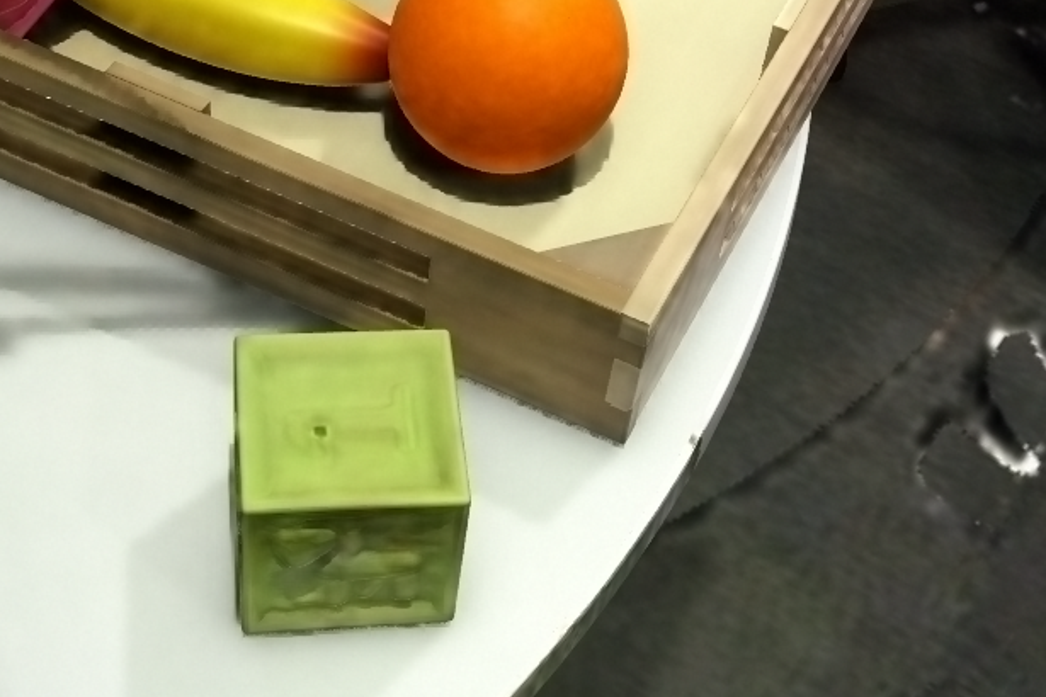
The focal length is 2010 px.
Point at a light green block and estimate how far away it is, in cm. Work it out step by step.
Pixel: (339, 498)
Opposite edges: (345, 331), (358, 627)
Size in the image = √((358 - 345)² + (627 - 331)²) = 296 px
Actual size ≈ 7.4 cm
Distance from the camera = focal length × actual size / size in the image = 2010 × 7.4 / 296 = 50.2 cm
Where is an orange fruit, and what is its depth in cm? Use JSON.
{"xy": [461, 39], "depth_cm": 56.3}
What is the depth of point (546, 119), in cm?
57.2
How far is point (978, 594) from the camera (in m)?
1.444
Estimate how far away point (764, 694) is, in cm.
136.0
